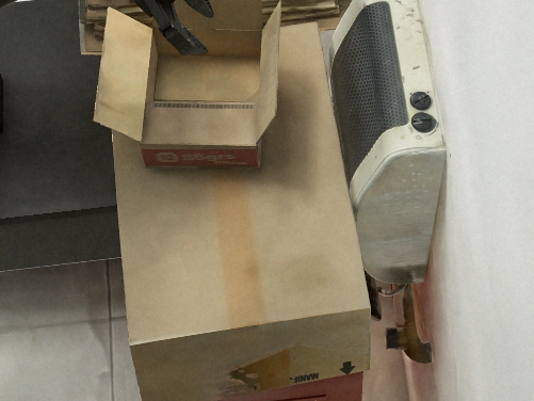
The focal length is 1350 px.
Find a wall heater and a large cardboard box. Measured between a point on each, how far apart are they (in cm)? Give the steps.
Wall heater: pixel (381, 167), depth ≈ 221.6 cm
Large cardboard box: pixel (214, 244), depth ≈ 228.5 cm
Offset across the image ≈ 30.7 cm
Depth offset = 228.5 − 221.6 = 6.9 cm
Distance = √(offset across the image² + depth offset²) = √(30.7² + 6.9²) = 31.5 cm
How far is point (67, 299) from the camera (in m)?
3.076
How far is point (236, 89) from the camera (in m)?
2.444
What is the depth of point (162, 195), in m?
2.334
